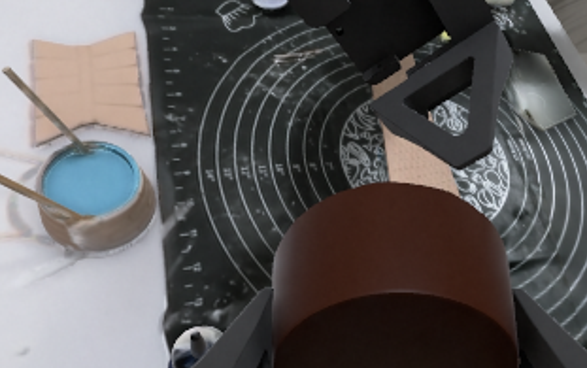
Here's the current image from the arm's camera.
> Okay, the flat silver-grey sheet at <535, 93> versus the dark brown round container at <367, 355>: which one's closer to the camera? Tell me briefly.
The dark brown round container is in front.
> How far would I have to move to get from the surface at <514, 83> to the dark brown round container at <367, 355> in a straight line (cm)? Tell me briefly.
They're about 42.0 cm apart.
> Let me check the distance from the flat silver-grey sheet at <535, 93> to the surface at <421, 285>. Give it in cm. Tell me briefly.
About 42.4 cm, straight-line.
> Quick one: the surface at <229, 53> nearer the lens than the surface at <421, 285>? Return a boolean.
false
> Where along the depth axis is the surface at <244, 227>, counting from the camera (cm)? Tell me briefly.
36.1 cm or so.
> Is the separation between the surface at <514, 83> and the camera under 100 cm? Return a boolean.
true
> the depth at the surface at <293, 282> (cm)? Tell me briefly.
The depth is 11.2 cm.
> i need the depth for the surface at <384, 250>
Give it in cm. Tell me briefly.
It's about 10.3 cm away.
